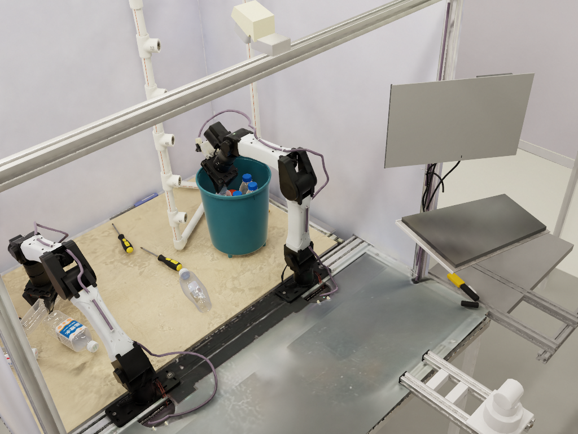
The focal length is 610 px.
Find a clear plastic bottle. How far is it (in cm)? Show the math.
Location: (71, 334)
Edges: (61, 342), (75, 320)
Size in pixels = √((75 − 61)² + (342 − 320)²) = 26 px
Real size ≈ 7.4 cm
Depth = focal length × real size ÷ size in pixels = 610 × 7.4 ÷ 26 = 173.6 cm
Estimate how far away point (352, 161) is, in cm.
199.6
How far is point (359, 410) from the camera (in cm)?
157.8
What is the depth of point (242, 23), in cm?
109.0
